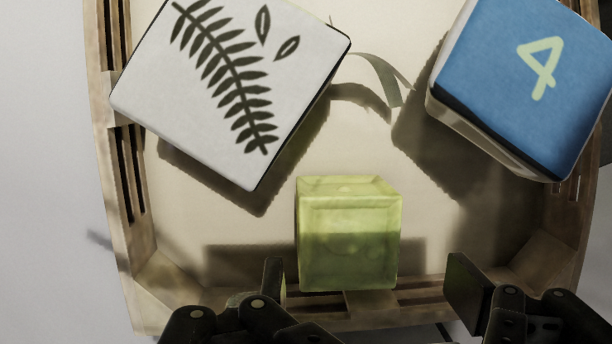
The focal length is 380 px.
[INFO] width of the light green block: 2.1 inches.
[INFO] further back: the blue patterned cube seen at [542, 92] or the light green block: The light green block.
